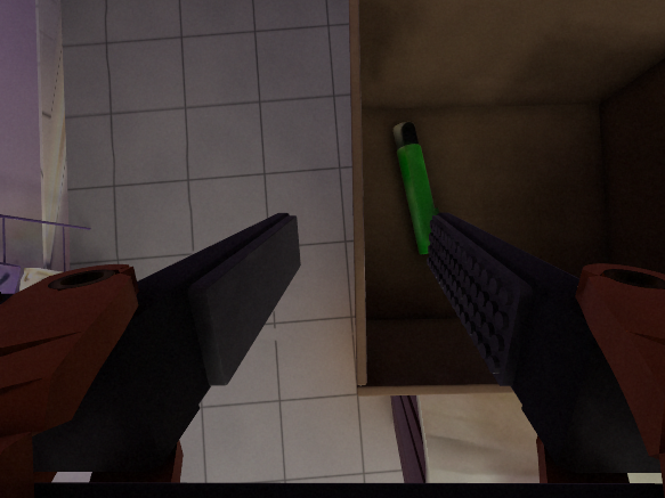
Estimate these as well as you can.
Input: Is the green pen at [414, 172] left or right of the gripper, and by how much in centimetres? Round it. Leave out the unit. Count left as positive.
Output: -4
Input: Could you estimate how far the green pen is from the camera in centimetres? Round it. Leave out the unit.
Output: 23
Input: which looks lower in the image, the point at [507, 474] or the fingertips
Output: the point at [507, 474]
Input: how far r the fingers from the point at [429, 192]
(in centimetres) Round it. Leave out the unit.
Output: 14
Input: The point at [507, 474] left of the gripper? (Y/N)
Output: N
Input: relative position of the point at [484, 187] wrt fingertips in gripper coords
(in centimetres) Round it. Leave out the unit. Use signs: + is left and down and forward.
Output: [-11, -1, 15]
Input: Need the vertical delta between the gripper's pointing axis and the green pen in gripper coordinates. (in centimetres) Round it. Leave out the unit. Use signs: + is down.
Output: -2
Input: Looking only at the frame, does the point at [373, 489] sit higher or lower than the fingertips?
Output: lower
